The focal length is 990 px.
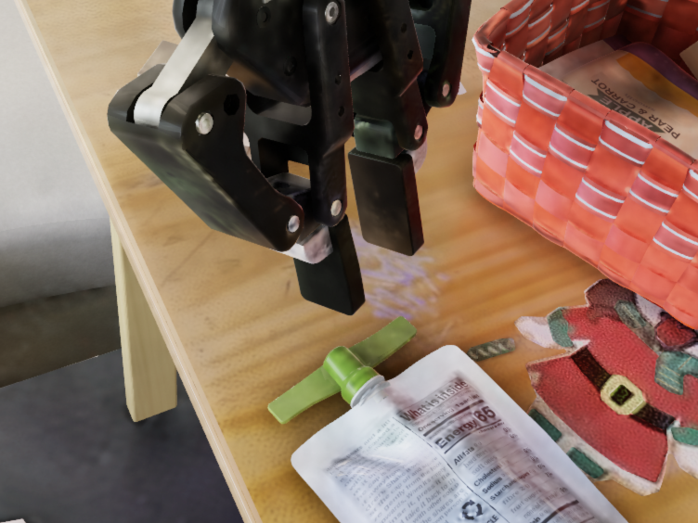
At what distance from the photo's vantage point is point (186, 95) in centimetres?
23.0

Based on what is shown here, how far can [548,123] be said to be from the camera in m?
0.360

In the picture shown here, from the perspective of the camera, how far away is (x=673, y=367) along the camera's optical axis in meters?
0.383

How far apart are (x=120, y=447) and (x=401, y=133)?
2.293ft

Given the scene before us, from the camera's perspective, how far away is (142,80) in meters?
0.241

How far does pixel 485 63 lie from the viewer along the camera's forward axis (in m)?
0.365

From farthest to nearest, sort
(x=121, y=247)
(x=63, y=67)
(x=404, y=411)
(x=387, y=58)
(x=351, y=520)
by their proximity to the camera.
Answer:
(x=121, y=247) → (x=63, y=67) → (x=404, y=411) → (x=351, y=520) → (x=387, y=58)

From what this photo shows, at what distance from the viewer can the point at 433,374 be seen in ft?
1.199

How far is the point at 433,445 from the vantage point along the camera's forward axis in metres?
0.335

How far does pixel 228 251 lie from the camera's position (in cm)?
40.2

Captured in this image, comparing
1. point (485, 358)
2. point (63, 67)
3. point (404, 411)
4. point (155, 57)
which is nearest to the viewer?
point (404, 411)

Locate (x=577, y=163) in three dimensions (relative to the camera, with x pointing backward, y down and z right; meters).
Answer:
(-0.360, -0.036, 0.083)

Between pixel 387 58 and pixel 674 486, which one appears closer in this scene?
pixel 387 58

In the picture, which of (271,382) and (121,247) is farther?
(121,247)

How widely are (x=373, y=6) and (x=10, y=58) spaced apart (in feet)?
3.411

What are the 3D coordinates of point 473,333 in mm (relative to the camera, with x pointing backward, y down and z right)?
(-387, 28, 49)

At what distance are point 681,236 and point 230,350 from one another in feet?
0.558

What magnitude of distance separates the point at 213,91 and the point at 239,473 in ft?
0.529

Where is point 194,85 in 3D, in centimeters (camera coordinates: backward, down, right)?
(-23.3, -4.2, -3.7)

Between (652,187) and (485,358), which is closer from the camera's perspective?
(652,187)

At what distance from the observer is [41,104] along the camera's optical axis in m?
1.159

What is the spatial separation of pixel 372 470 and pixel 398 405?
1.14 inches

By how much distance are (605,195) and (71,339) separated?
0.991m
